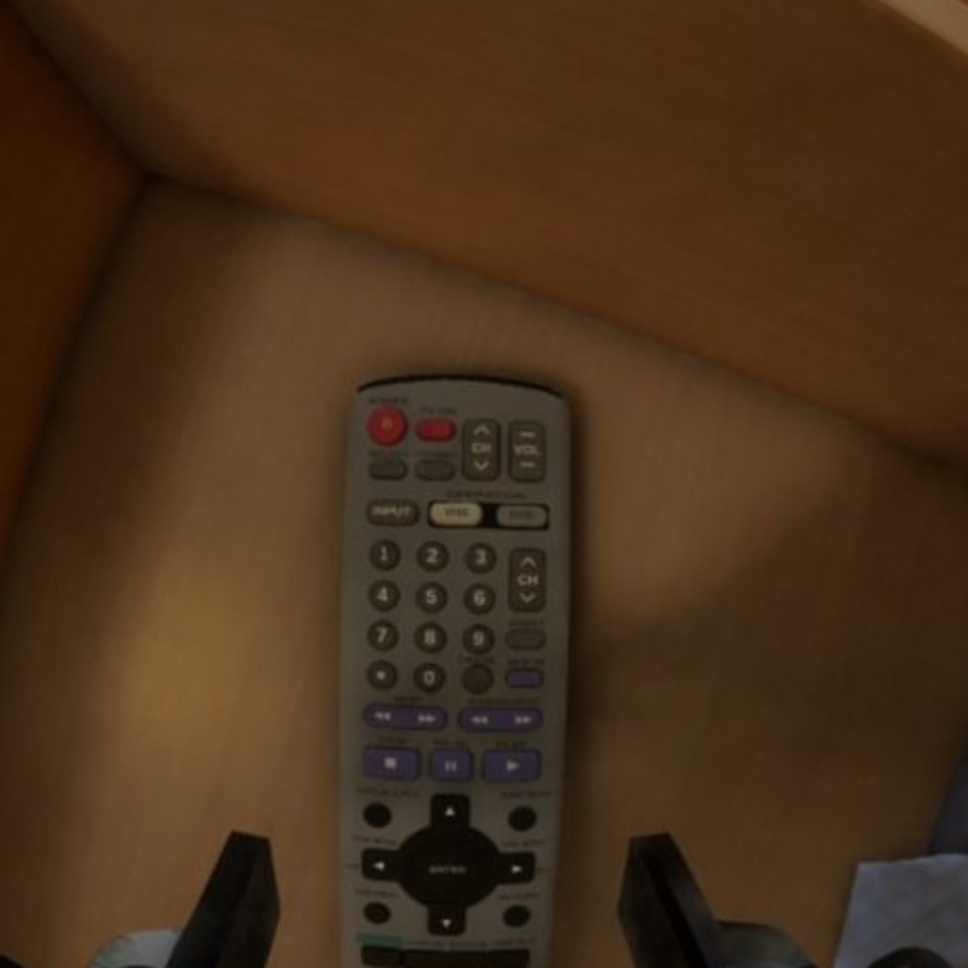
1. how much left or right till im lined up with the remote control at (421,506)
Should be 0.6 centimetres left.
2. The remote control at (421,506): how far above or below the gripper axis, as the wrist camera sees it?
Just 6.1 centimetres up.
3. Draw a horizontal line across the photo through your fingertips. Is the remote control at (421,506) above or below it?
In the photo, the remote control at (421,506) is above the fingertips.
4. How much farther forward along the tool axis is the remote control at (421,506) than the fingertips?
4.5 centimetres more.
